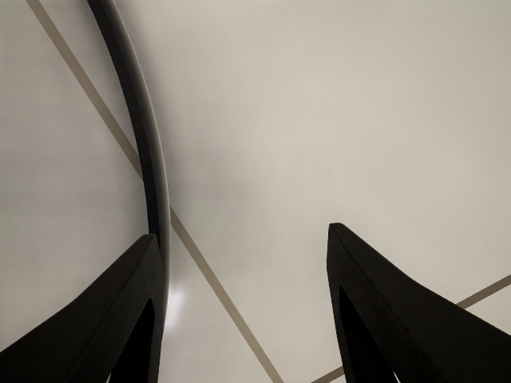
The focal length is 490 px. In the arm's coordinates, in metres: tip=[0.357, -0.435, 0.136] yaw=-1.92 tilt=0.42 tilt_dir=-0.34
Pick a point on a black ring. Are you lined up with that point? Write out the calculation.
Black ring: at (156, 202)
Where the gripper would land: (243, 210)
Gap right in the image ≈ -0.024 m
Gap up in the image ≈ 0.007 m
Image right, in the arm's axes = (cos(yaw), sin(yaw)) = (cos(-1.92), sin(-1.92)) = (-0.342, -0.940)
Image up, in the arm's axes = (-sin(yaw), cos(yaw)) = (0.940, -0.342)
Move = gap right × image right + gap up × image up = -0.024 × (-0.342, -0.940) + 0.007 × (0.940, -0.342) = (0.015, 0.020) m
Goal = tip + move = (0.357, -0.435) + (0.015, 0.020) = (0.372, -0.415) m
Length of the move = √(0.015² + 0.020²) = 0.025 m
Lined up (within 0.02 m)? 0.025 ≥ 0.02, so no
